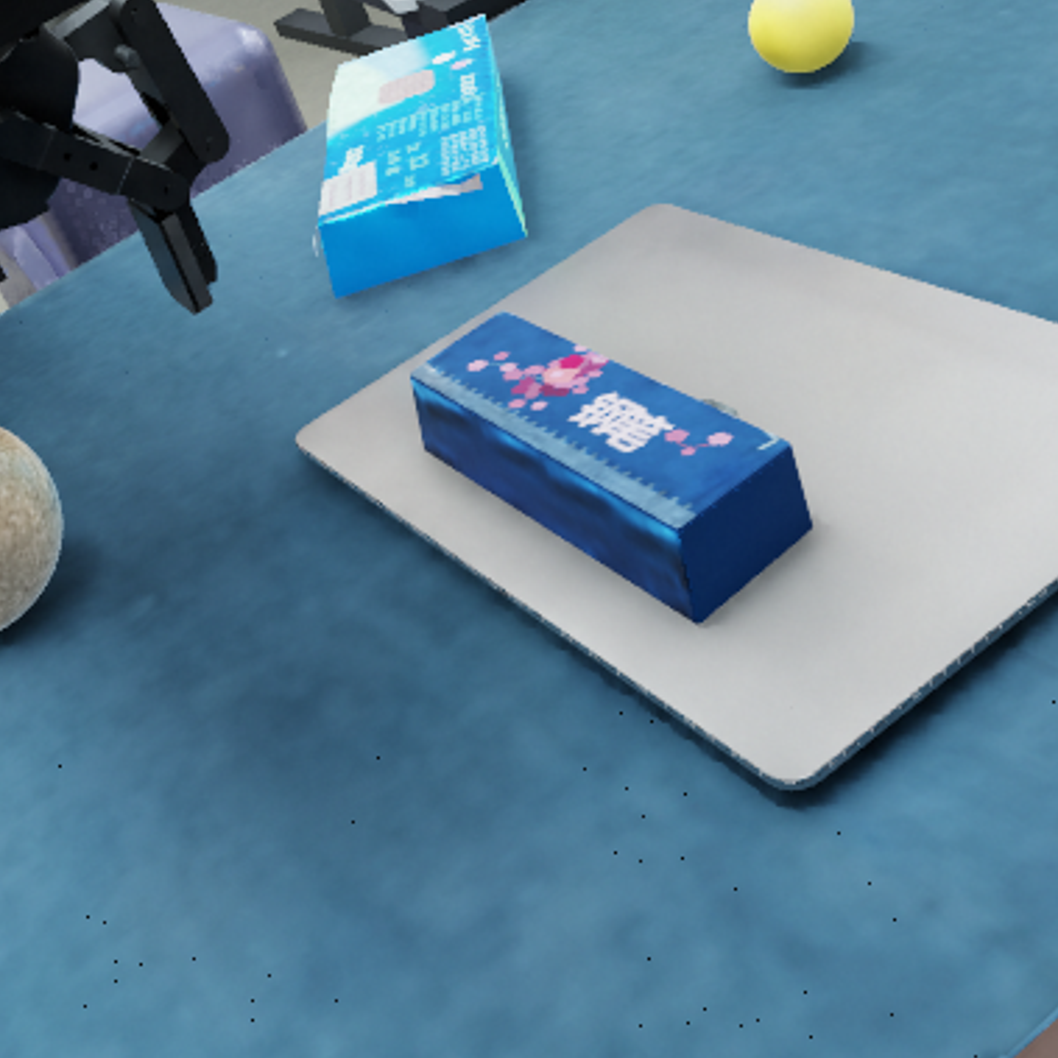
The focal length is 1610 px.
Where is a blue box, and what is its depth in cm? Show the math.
Pixel: (556, 442)
Opposite edges: (556, 535), (656, 380)
Apparent size = √((656 − 556)² + (535 − 380)²) = 184 px
True size ≈ 6.4 cm
Distance from the camera = focal length × true size ÷ apparent size = 1610 × 6.4 ÷ 184 = 56.0 cm
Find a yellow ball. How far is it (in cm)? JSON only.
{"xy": [810, 34], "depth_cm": 79.6}
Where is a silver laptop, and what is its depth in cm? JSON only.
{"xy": [956, 470], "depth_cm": 52.4}
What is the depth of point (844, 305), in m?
0.626
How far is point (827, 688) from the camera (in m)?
0.466
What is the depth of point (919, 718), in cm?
46.3
